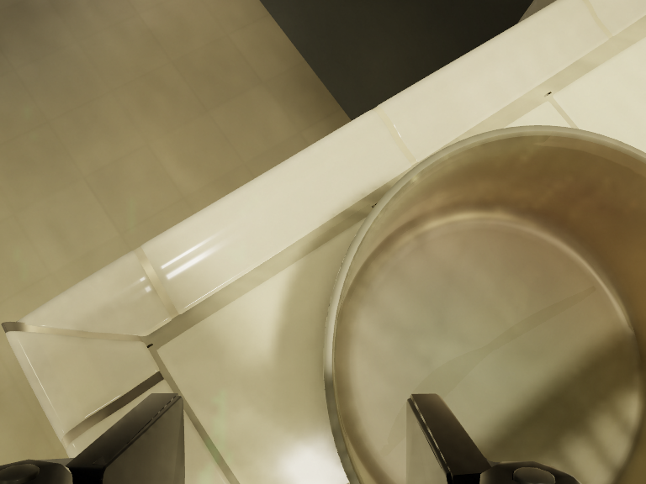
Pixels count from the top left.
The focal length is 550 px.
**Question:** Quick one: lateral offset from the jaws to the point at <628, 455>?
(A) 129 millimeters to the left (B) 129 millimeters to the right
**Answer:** (B) 129 millimeters to the right

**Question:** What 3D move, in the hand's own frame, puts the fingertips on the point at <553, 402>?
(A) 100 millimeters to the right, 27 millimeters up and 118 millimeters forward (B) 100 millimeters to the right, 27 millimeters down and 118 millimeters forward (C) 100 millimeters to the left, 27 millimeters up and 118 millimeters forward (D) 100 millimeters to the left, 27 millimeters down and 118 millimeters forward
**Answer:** (B) 100 millimeters to the right, 27 millimeters down and 118 millimeters forward

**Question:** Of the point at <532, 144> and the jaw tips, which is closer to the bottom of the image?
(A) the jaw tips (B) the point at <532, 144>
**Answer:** (A) the jaw tips

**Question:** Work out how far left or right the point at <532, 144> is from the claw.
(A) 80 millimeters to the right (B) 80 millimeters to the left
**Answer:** (A) 80 millimeters to the right

